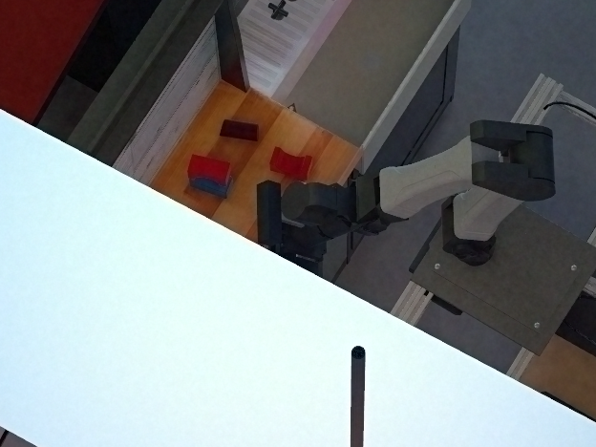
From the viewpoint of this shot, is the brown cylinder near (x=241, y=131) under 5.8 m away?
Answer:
yes
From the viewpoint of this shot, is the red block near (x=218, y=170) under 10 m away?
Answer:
yes
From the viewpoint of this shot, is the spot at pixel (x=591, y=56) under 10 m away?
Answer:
yes
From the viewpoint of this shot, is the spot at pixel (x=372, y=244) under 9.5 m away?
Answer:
yes
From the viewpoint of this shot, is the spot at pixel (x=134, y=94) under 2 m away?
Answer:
no
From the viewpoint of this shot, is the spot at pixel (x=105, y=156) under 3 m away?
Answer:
no
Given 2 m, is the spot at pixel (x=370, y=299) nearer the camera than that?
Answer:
no
